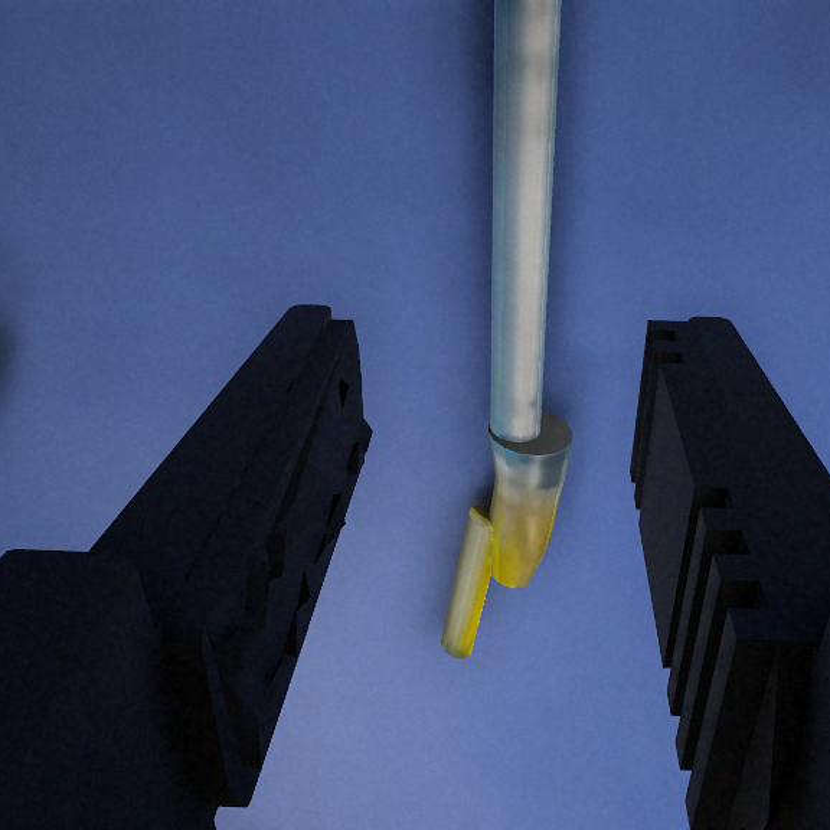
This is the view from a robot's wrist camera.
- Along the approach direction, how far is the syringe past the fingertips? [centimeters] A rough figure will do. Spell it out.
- Two centimetres
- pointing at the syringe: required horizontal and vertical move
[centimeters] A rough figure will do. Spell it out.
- Zero centimetres right, two centimetres down
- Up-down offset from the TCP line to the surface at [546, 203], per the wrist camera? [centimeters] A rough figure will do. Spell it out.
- One centimetre up
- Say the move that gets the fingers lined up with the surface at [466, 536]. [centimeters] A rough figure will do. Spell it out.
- One centimetre left, four centimetres down
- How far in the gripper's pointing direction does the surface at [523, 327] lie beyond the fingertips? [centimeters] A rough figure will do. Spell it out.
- Two centimetres
